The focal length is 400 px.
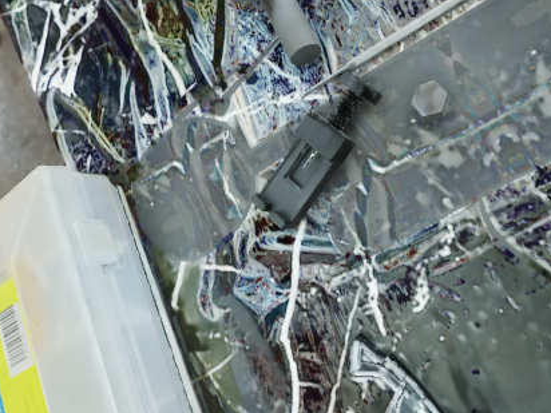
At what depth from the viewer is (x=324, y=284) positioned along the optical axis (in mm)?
209

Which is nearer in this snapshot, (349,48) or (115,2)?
(349,48)

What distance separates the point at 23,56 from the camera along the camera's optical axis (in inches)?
12.40

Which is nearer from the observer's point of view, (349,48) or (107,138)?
(349,48)

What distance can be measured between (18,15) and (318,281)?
0.282 m

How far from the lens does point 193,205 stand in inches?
9.81

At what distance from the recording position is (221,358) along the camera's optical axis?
0.240 metres

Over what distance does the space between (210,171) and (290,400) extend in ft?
0.431

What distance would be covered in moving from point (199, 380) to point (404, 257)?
138 mm

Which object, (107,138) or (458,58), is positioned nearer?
(458,58)

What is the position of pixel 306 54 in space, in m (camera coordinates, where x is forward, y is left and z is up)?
(0.202, -0.018, 0.079)

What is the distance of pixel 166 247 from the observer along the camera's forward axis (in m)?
0.258

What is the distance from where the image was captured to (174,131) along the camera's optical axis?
0.839 ft

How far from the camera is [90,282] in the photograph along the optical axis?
0.721 feet

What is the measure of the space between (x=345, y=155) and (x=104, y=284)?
0.443 ft

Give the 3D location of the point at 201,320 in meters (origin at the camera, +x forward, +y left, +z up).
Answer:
(0.246, 0.038, -0.063)

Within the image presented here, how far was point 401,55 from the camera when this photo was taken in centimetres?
18.7
